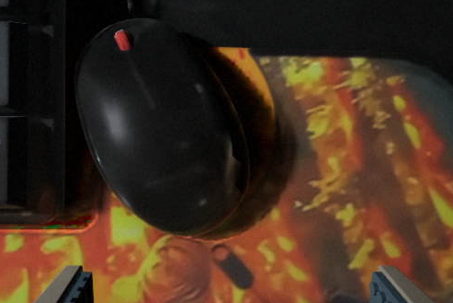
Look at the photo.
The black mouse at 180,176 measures 0.06 m across.
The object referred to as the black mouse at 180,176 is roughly 0.10 m long.
